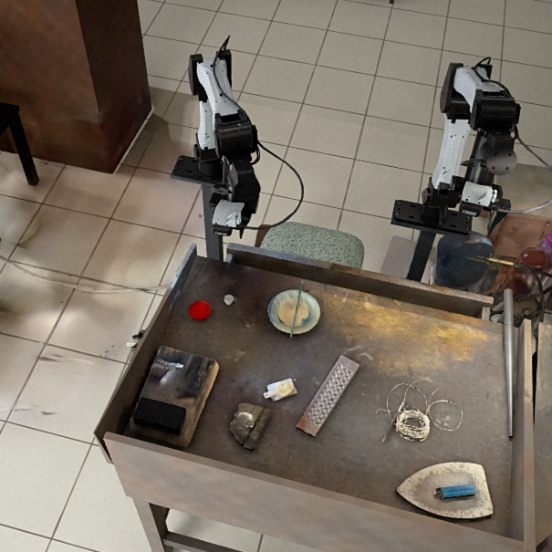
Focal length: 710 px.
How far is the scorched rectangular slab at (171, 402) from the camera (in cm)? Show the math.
Physical size ≈ 19.8 cm
Edge pixels: (157, 438), (190, 354)
Size in the image = √((190 − 157)² + (438 − 354)²) = 90 px
Distance from the camera = focal length × physical size ÷ size in the image = 710 × 19.8 ÷ 90 = 156.2 cm
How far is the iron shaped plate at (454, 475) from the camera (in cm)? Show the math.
Physical size ≈ 18.9 cm
Edge pixels: (396, 490), (489, 490)
Size in the image = 489 − 396 = 93 px
Distance from the camera = focal length × physical size ÷ size in the image = 710 × 18.9 ÷ 93 = 144.3 cm
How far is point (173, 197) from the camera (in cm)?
300.6
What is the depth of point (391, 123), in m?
3.332
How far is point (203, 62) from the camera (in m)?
1.561
